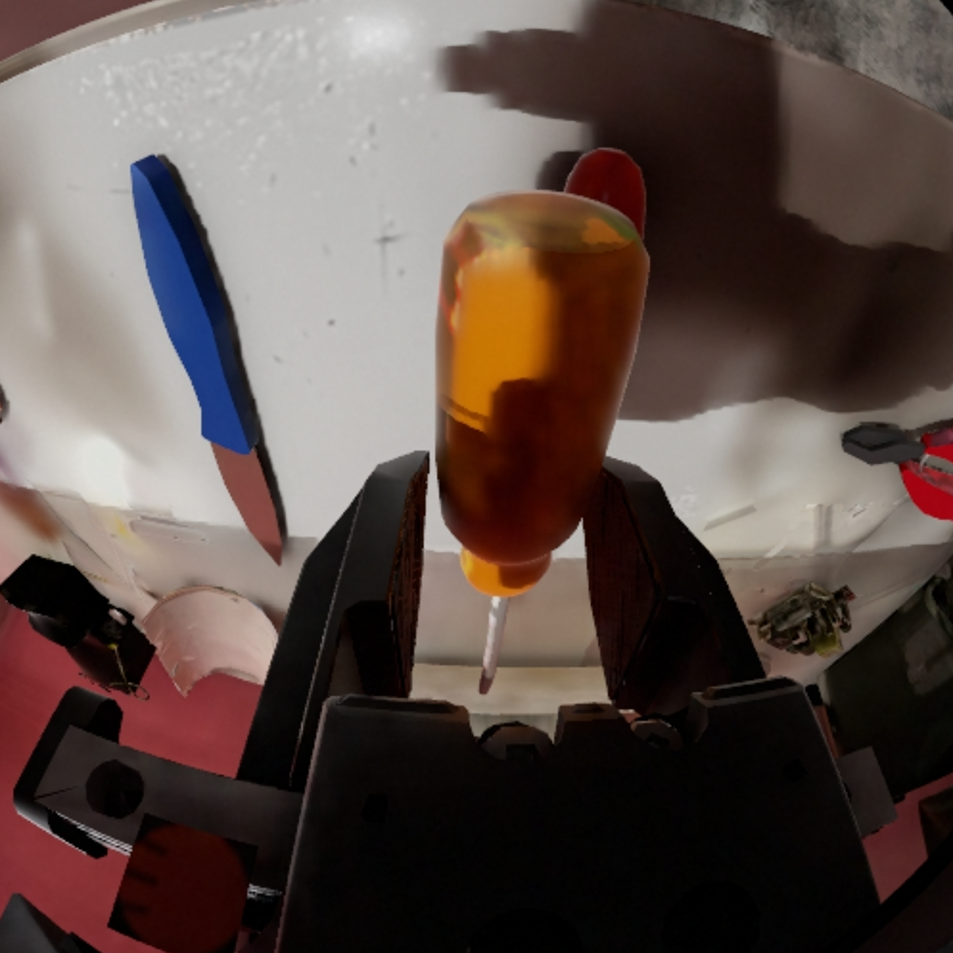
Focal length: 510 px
From the gripper's perspective, how far above or below its aim is the curved housing cover at (246, 649)? -> 26.8 cm down
How far ahead of the fingertips, along the gripper's axis, is the circuit board at (796, 608)? -> 8.3 cm
Is the curved housing cover at (246, 649) on the left or right of the gripper as seen in the photo? -> Left
What is the current distance between the fingertips and the red handled pliers at (892, 445)? -> 18.1 cm
is the circuit board at (796, 608) on the gripper's right side
True or false? -> True
From what the wrist cam shows, up or down to be dead-on the circuit board at (796, 608)? -> Down
